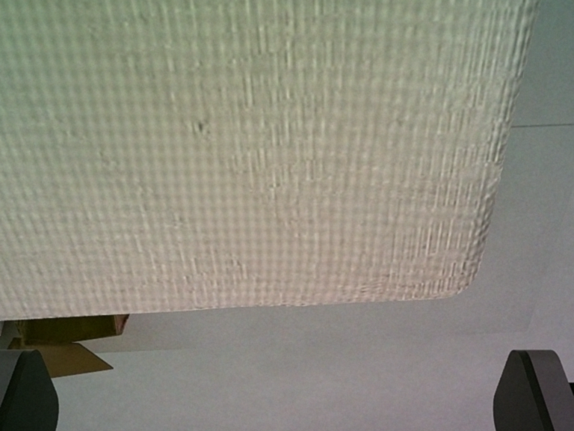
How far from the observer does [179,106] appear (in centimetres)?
42.9

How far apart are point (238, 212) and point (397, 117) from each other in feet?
0.449

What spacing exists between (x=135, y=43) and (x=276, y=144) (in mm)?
113

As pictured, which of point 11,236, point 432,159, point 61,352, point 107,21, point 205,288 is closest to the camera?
point 107,21

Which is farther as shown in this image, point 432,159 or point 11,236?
point 11,236

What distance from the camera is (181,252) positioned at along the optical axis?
1.704 ft

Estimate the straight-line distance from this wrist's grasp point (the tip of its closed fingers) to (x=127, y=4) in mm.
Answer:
307

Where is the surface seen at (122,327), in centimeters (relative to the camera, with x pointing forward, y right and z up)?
(123.4, -30.6, -20.8)

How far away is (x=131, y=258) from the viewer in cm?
52.2

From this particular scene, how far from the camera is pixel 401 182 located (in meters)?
0.478

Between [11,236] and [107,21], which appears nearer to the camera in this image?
[107,21]

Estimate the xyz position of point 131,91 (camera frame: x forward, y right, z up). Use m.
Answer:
(0.421, -0.099, 0.079)

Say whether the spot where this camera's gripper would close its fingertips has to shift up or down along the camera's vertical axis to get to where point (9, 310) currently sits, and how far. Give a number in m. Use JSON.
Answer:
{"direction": "down", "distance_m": 0.054}

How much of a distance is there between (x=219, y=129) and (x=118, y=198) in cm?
9.7

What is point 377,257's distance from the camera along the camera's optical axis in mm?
530

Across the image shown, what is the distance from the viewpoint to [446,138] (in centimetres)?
45.3

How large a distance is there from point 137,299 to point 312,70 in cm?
25.6

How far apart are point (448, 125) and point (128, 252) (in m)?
0.260

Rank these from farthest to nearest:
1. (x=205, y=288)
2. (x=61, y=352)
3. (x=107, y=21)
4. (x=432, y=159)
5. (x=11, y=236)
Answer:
(x=61, y=352), (x=205, y=288), (x=11, y=236), (x=432, y=159), (x=107, y=21)

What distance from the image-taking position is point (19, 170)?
0.460 m

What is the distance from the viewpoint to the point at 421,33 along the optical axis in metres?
0.399

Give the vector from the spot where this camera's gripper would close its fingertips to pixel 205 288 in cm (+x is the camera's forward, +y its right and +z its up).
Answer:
(41.9, -6.6, -3.4)

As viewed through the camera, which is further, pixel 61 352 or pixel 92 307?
pixel 61 352

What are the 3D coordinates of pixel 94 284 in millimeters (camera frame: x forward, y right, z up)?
(541, -157, -57)

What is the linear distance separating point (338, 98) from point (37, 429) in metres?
0.339

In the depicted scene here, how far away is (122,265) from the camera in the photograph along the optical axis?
527 mm

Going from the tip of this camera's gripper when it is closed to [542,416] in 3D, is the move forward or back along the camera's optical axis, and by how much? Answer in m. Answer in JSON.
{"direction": "back", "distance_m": 0.023}
